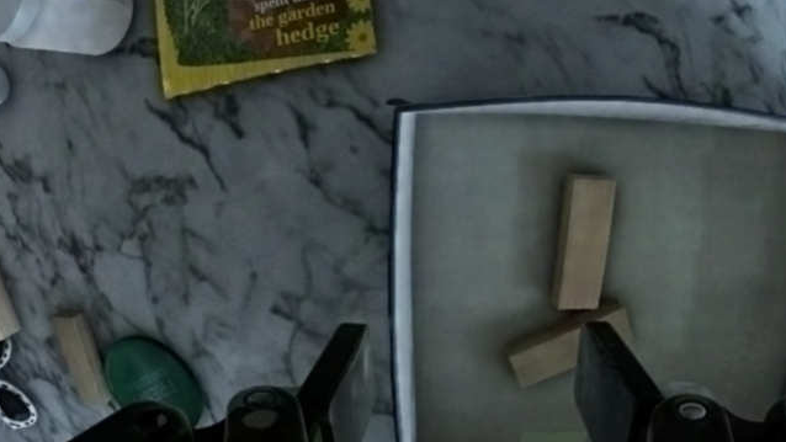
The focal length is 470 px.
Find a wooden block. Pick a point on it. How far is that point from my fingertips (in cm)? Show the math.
Where the fingertips would meet: at (473, 356), depth ≈ 11.0 cm
Wooden block: at (578, 230), depth ≈ 25.1 cm
Ahead = object depth - fingertip depth = 25.1 - 11.0 = 14.1 cm
Right of the fingertips ≈ 6.2 cm
Down from the fingertips ≈ -2.3 cm
Total distance = sqrt(ahead^2 + right^2 + down^2) = sqrt(14.1^2 + 6.2^2 + (-2.3)^2) = 15.6 cm
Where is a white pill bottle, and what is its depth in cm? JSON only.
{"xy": [76, 11], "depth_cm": 17.3}
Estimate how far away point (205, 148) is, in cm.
24.7
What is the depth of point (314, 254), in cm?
26.4
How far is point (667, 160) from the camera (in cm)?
26.3
